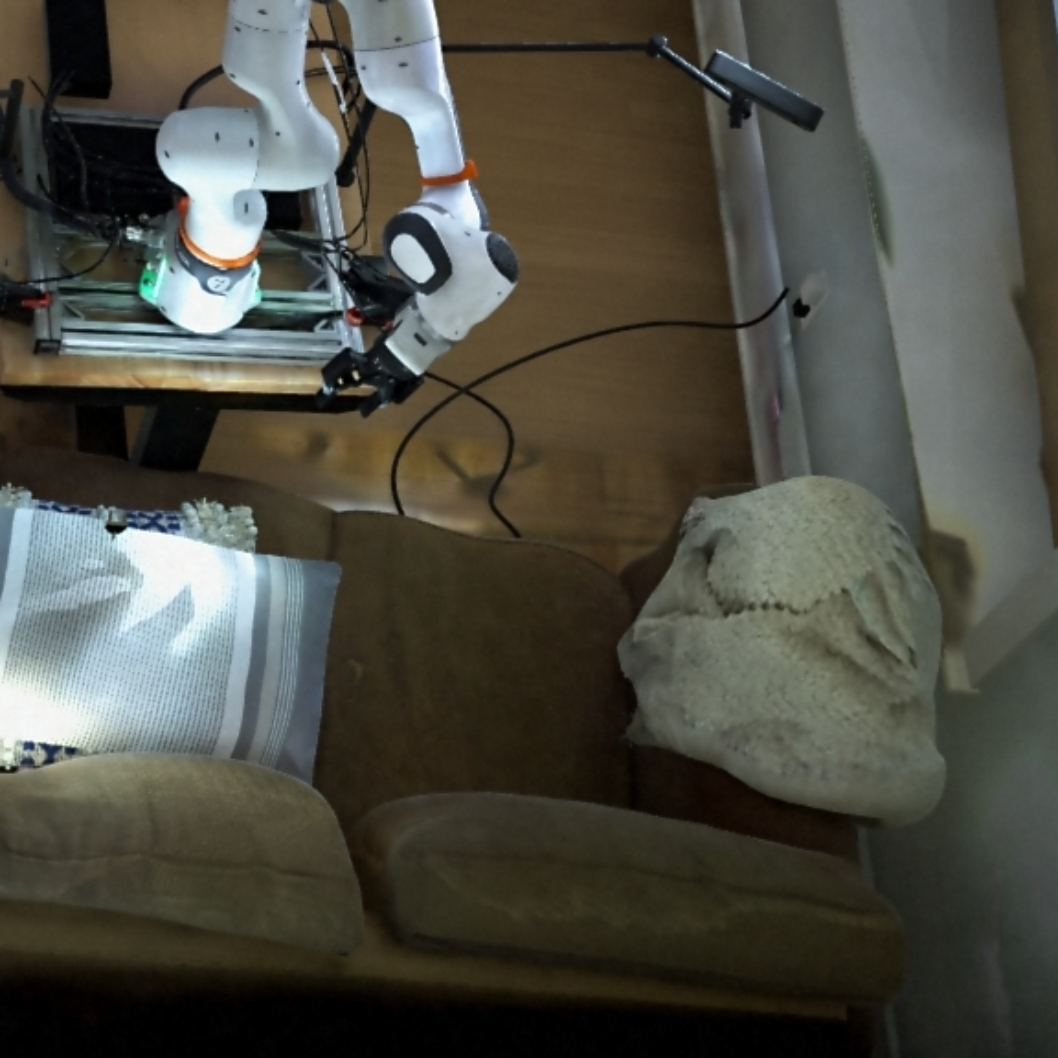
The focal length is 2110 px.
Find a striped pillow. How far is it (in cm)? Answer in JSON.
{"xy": [226, 676], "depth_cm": 294.8}
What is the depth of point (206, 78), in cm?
346.7
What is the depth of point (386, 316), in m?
3.25
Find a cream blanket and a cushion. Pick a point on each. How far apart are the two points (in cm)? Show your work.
Cream blanket: pixel (816, 676), depth ≈ 306.0 cm
Cushion: pixel (292, 877), depth ≈ 265.3 cm
Difference in the image plane ≈ 79.0 cm
Depth difference = 306.0 - 265.3 = 40.7 cm
Straight-line distance = √(difference in the image plane² + depth difference²) = √(79.0² + 40.7²) = 88.9 cm
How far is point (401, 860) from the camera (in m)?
2.72
